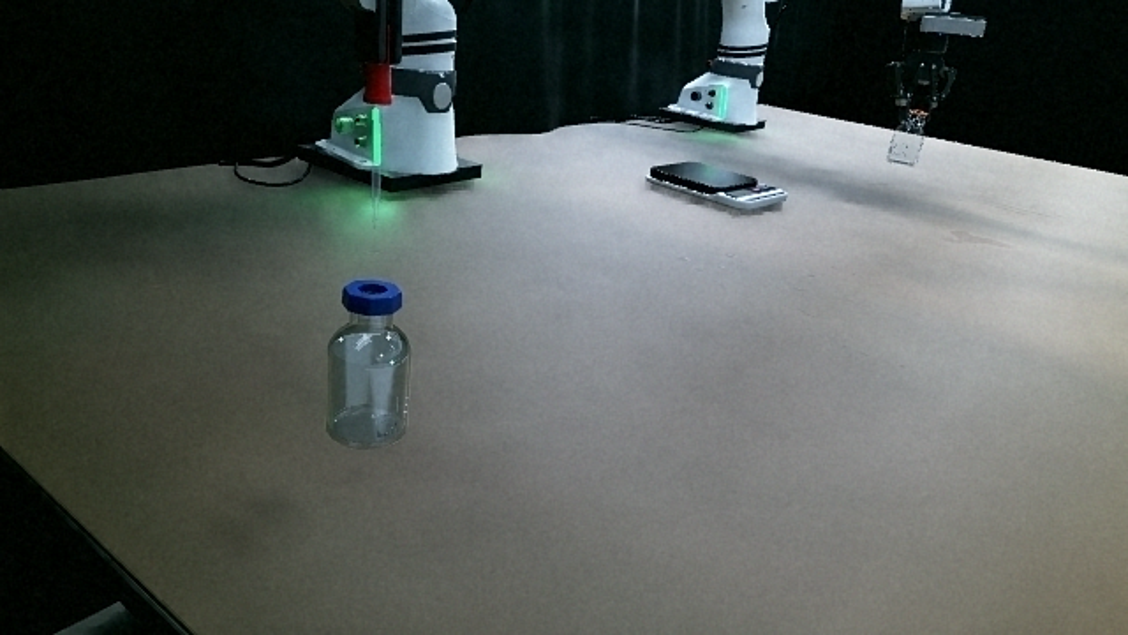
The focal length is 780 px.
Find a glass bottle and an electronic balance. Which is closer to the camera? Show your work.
Glass bottle: pixel (365, 410), depth ≈ 50.1 cm
Electronic balance: pixel (684, 177), depth ≈ 125.9 cm
Depths: 50.1 < 125.9
Closer to the camera: glass bottle
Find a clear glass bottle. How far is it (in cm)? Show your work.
Pixel: (912, 143)
Edges: (901, 165), (915, 109)
Size in the image = √((915 − 901)² + (165 − 109)²) = 58 px
Actual size ≈ 10.4 cm
Distance = focal length × actual size / size in the image = 780 × 10.4 / 58 = 139.9 cm
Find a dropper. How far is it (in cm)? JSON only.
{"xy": [374, 85], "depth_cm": 45.2}
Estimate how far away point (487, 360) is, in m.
0.658
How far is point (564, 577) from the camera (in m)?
0.430
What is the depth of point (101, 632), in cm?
126.7
